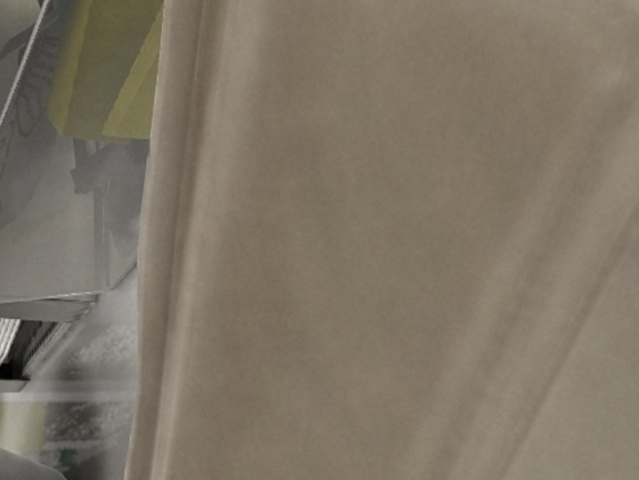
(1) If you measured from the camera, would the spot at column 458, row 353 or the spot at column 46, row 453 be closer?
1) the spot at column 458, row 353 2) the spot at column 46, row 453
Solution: 1
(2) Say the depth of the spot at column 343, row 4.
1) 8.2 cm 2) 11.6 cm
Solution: 1
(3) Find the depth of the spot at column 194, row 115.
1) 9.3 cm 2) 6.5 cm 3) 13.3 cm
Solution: 1
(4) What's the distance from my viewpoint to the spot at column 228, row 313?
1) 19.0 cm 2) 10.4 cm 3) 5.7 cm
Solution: 2
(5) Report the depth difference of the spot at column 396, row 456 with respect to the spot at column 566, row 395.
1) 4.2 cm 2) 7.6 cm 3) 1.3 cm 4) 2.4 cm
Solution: 4
